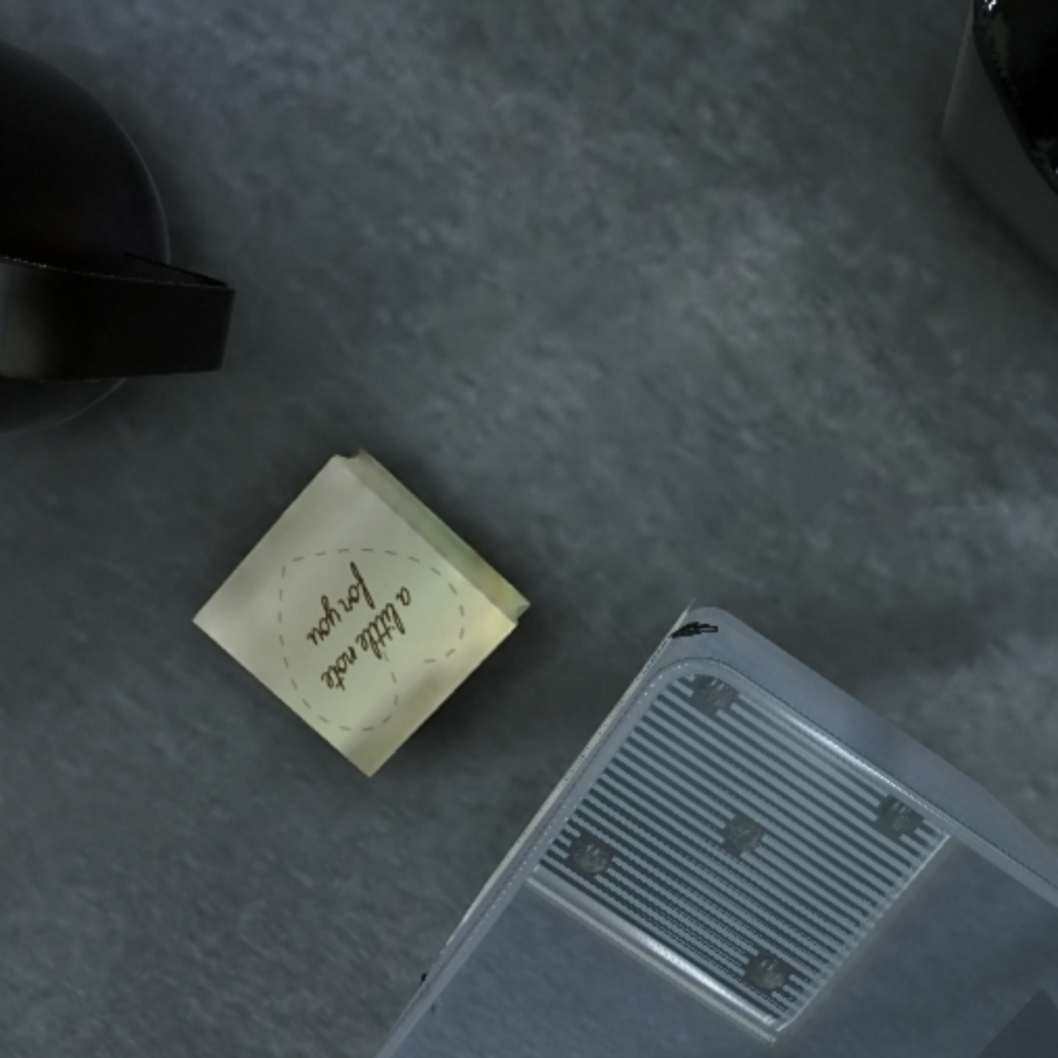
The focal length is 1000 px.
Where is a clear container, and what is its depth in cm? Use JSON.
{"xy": [825, 900], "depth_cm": 23.2}
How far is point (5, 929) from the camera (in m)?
0.263
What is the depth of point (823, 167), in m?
0.203
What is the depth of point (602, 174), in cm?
20.7
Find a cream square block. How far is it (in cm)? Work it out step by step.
Position in the image: (387, 637)
Edges: (270, 528), (452, 691)
Size in pixels = sqrt((452 - 270)^2 + (691 - 528)^2) = 244 px
True size: about 5.0 cm
Distance from the camera = focal length * true size / size in pixels = 1000 * 5.0 / 244 = 20.5 cm
